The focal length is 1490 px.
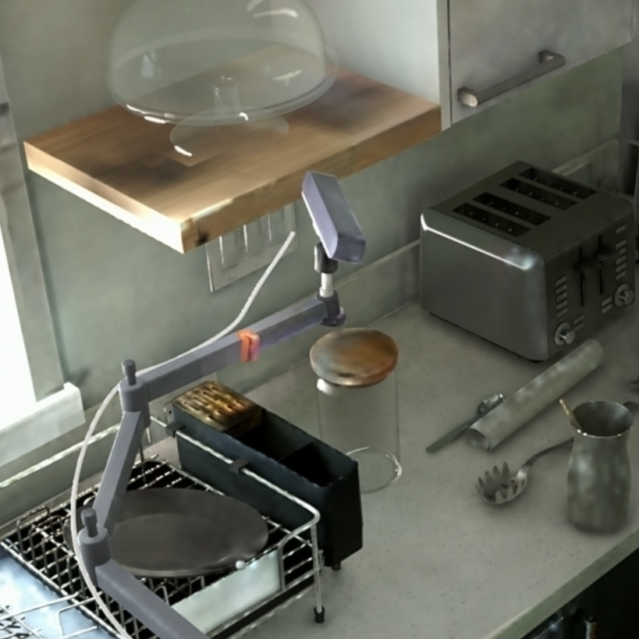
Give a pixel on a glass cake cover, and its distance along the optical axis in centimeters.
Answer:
(241, 27), 165.6 centimeters

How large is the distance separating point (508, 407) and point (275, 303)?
39.7 centimetres

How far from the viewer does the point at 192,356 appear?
5.033 ft

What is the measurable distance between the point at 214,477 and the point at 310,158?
45.8 centimetres

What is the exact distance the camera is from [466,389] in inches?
89.07

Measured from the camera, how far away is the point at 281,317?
5.215 feet

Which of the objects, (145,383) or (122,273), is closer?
(145,383)

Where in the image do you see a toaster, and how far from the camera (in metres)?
(486, 259), 2.268 metres

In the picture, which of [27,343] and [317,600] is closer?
[317,600]

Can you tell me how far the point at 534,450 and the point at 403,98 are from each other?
0.559 m

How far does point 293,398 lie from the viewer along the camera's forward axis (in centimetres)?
227.4

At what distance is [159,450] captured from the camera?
2.185 metres

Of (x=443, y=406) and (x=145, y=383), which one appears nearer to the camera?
(x=145, y=383)

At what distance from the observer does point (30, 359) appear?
1.984m

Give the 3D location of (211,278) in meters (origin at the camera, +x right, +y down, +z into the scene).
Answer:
(-0.157, -0.059, 2.169)

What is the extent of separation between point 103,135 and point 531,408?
749 mm

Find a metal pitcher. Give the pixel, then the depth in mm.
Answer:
(605, 448), 1891 mm

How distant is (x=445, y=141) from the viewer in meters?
2.415

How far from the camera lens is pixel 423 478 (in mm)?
2086

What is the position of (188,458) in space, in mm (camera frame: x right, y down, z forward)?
(-174, 185, 1980)

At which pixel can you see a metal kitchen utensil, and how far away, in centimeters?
(520, 477), 205.4 centimeters
